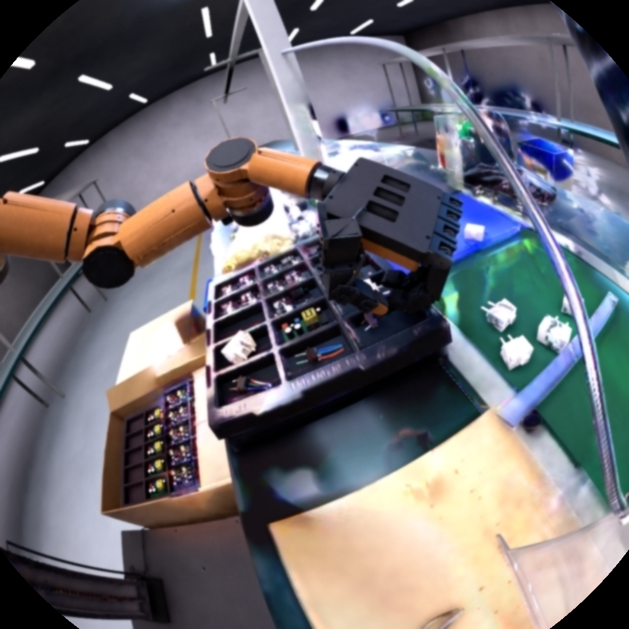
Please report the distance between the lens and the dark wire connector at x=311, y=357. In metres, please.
0.374
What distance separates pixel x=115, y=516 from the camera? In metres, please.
0.512
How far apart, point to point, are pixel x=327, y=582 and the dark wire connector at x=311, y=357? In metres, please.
0.301
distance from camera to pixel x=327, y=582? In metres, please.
0.199
